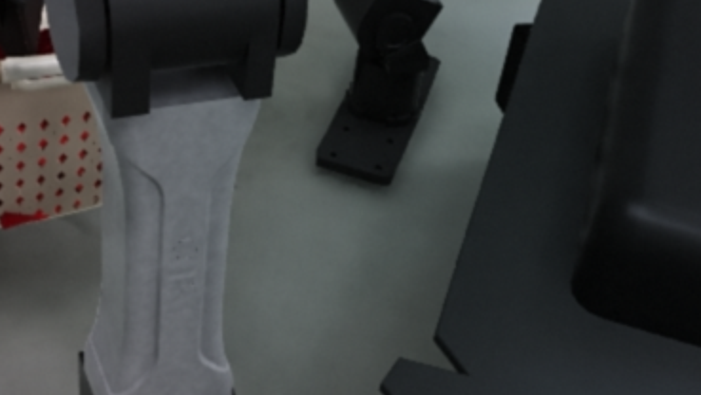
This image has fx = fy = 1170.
- From where this photo was taken, how far away is the point at column 700, row 240?
- 55.5cm.
- camera to the point at column 84, row 206 distance pls
- 78.3cm.
- How far is the point at column 591, row 154 from me, looking through this camera?
- 70.2cm.
- I need to know which is nearer the camera, the point at column 401, row 228 or the point at column 606, row 375.
- The point at column 606, row 375.
- Which is nearest the camera out of the point at column 565, row 255 and the point at column 185, row 177?
- The point at column 185, row 177.
- Not the pixel distance, the real one: how far is the point at column 565, row 255 from the point at column 591, row 154?
- 9.8cm.
